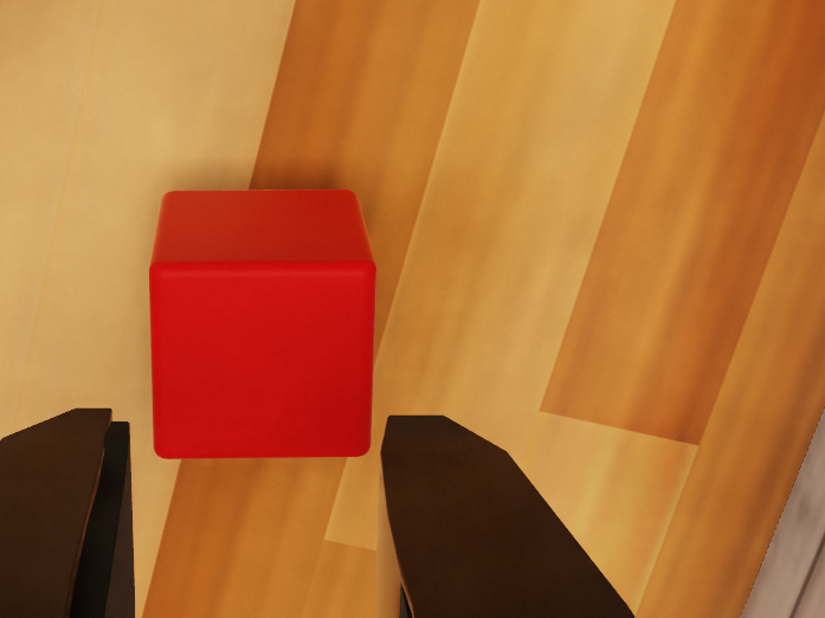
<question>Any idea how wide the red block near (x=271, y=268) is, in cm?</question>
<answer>about 3.0 centimeters</answer>
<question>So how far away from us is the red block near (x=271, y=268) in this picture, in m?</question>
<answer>about 0.167 meters</answer>
